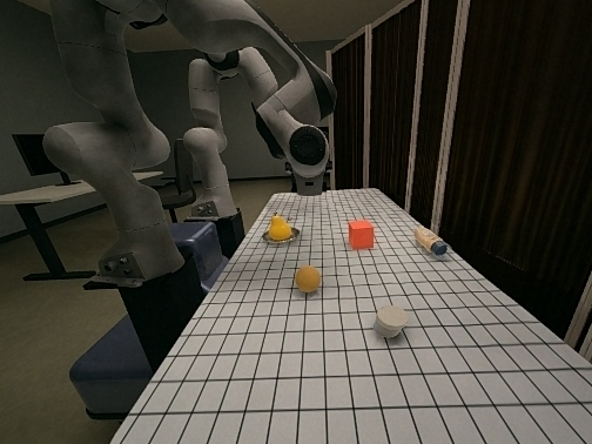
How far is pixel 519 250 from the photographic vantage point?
0.81 m

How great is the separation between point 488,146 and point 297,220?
0.76 metres

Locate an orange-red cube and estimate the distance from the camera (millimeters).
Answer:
(356,231), 718 millimeters

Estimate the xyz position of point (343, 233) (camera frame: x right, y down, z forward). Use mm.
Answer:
(182, 42, 866)

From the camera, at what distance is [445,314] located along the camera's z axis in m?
0.44

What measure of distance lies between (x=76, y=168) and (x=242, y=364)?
0.51 meters

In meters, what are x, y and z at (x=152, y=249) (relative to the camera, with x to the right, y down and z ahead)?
(-0.367, 0.074, 0.669)

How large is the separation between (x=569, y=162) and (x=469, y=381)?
79.7 centimetres

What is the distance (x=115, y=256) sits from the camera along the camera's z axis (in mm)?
668

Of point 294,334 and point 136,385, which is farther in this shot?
point 136,385

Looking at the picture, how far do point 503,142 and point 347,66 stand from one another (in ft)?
4.48

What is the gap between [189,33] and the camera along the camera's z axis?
0.47 metres

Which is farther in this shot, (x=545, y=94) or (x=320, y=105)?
(x=545, y=94)

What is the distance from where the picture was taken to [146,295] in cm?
69.1

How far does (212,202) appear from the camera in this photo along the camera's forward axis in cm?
112.3

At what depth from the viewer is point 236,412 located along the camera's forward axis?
12.94 inches

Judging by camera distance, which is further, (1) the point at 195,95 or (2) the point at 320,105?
(1) the point at 195,95

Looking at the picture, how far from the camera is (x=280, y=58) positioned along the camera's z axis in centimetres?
49.1
